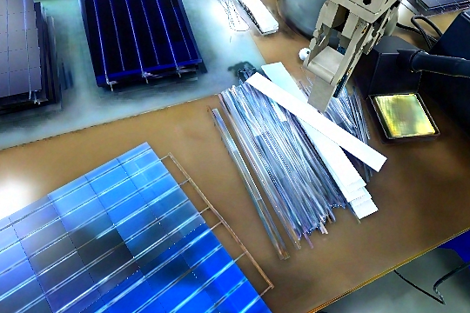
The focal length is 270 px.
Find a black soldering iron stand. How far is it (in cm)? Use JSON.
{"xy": [385, 69], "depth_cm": 33.2}
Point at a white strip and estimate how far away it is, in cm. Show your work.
Pixel: (358, 149)
Edge pixels: (250, 77), (382, 165)
Span in the image = sqrt((382 - 250)^2 + (165 - 77)^2) = 159 px
Real span ≈ 18.4 cm
Depth = focal length * real span / span in the image = 270 * 18.4 / 159 = 31.2 cm
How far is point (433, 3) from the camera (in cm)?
46.6
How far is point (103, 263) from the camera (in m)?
0.228
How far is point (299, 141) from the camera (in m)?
0.308
